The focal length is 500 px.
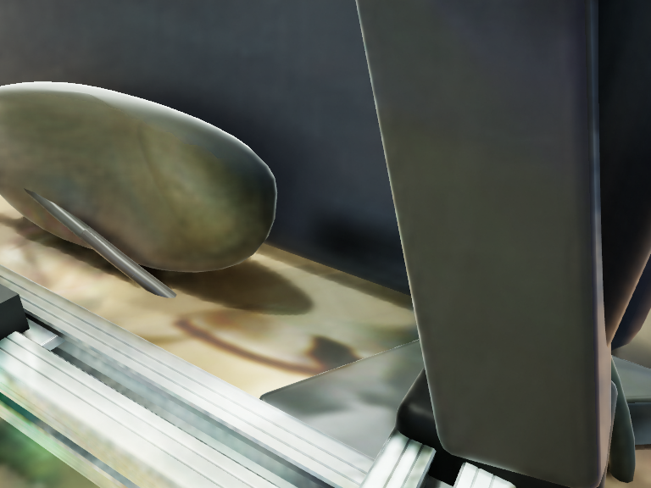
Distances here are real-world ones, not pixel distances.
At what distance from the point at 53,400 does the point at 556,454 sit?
0.14 meters

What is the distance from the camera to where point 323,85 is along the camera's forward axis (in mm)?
224

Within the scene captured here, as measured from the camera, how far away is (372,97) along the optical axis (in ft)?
0.70

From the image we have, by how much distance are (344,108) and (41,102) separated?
0.486 ft

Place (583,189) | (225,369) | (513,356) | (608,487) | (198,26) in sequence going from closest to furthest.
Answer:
(583,189) → (513,356) → (608,487) → (225,369) → (198,26)

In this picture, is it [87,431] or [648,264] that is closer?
[87,431]

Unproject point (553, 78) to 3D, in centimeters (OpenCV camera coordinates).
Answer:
(3.8, -2.7, 8.4)

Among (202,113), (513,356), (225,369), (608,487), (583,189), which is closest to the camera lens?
(583,189)

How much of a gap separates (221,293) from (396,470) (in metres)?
0.15

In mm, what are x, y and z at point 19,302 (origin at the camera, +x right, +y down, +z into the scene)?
(-108, 20, 178)

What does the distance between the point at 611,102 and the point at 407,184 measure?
4.1cm

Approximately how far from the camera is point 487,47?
0.284 ft

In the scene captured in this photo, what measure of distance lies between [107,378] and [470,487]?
0.410 feet

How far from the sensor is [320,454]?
0.14 meters

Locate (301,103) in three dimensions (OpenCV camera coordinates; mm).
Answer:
(-11, -65, 234)

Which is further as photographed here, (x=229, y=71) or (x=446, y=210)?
(x=229, y=71)

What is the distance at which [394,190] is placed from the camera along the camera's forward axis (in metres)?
0.11

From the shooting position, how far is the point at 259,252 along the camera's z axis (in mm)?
296

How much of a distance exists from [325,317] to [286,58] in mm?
123

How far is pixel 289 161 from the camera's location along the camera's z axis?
25.1 cm

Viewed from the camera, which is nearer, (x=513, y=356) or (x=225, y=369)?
(x=513, y=356)

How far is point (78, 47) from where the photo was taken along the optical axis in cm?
29.7

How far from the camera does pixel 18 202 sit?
28.1 cm
